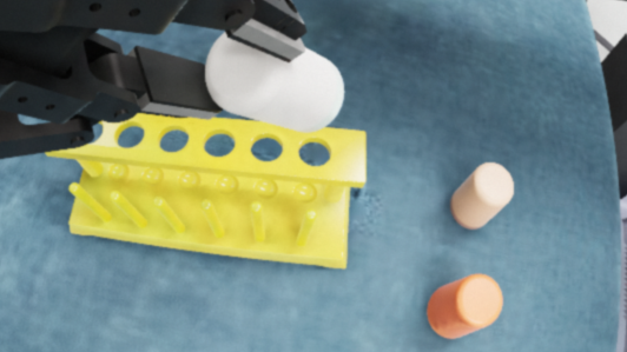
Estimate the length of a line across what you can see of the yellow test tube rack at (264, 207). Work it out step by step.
Real size ≈ 22.6 cm
Edges: (82, 172), (349, 199)
Apparent size = √((349 - 82)² + (199 - 172)²) = 268 px
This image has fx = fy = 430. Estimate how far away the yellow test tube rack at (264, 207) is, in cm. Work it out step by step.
Distance from the camera = focal length · real size / apparent size = 430 · 22.6 / 268 = 36.3 cm
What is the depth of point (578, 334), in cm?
28.7
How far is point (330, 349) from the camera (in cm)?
30.4
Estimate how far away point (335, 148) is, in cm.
28.2
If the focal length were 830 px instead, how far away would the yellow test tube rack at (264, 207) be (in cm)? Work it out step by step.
Distance from the camera = focal length · real size / apparent size = 830 · 22.6 / 268 = 70.0 cm
